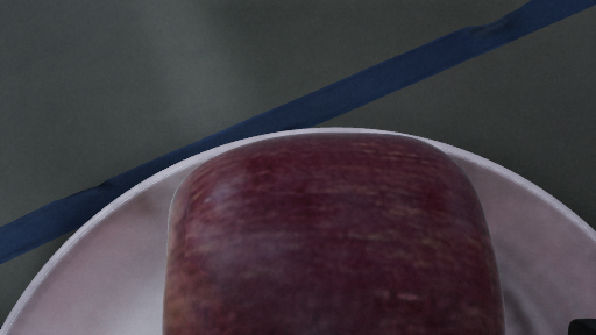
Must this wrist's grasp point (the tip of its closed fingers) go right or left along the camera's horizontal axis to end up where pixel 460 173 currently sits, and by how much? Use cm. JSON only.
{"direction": "right", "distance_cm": 2.6}

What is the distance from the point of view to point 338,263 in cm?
9.9

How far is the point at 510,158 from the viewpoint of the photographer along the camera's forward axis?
18.5 centimetres

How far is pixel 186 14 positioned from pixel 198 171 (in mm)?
80

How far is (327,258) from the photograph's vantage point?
3.91 inches

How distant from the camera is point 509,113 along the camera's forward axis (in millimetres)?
186

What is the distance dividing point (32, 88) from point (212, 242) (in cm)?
10.9

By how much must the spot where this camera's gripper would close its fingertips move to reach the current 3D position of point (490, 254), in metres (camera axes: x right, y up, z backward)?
(0.029, 0.019, -0.001)

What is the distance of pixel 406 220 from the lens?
4.12 inches

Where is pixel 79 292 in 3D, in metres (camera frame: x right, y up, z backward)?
(-0.060, -0.035, -0.161)

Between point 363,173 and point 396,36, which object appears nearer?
point 363,173

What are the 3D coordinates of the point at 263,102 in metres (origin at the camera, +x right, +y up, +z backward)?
(-0.011, 0.020, -0.184)

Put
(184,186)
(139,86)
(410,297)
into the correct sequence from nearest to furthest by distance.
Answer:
(410,297) < (184,186) < (139,86)

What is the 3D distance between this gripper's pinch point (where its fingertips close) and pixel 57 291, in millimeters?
85

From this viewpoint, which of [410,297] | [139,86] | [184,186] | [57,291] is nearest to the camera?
[410,297]

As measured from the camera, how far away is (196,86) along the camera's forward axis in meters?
0.18

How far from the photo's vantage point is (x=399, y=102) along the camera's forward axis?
0.18 metres

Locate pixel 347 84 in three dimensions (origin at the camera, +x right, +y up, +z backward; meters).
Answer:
(0.016, 0.026, -0.185)

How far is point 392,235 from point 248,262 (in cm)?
2.6

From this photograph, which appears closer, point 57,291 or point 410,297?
point 410,297

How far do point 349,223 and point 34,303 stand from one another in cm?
9.4

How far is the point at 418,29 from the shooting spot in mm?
187

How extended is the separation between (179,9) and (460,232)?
0.12m

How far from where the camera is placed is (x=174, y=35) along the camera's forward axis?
0.18 m

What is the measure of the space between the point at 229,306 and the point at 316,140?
4.1cm

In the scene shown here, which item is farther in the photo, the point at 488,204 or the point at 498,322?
the point at 488,204
